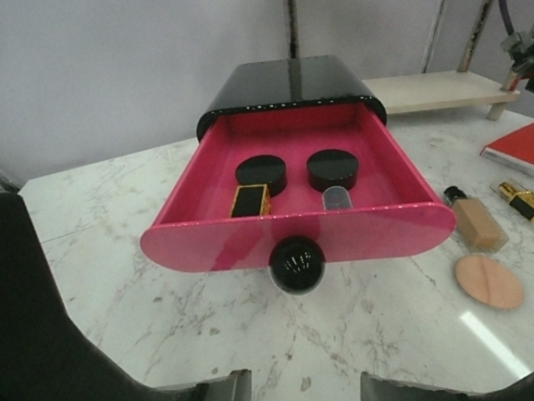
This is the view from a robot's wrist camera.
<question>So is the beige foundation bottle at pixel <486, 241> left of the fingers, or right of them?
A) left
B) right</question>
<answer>B</answer>
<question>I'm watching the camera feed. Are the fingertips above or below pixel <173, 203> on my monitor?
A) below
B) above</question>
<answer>A</answer>
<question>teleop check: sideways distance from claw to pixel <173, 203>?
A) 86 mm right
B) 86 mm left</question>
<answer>B</answer>
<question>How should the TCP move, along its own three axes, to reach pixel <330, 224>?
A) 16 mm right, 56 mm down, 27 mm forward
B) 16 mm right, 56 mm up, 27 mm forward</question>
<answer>B</answer>
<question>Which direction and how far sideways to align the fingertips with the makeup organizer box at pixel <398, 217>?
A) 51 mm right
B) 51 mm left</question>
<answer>A</answer>
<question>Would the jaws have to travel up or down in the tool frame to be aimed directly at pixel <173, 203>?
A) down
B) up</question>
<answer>B</answer>
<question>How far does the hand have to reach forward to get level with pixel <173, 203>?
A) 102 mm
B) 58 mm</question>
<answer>B</answer>
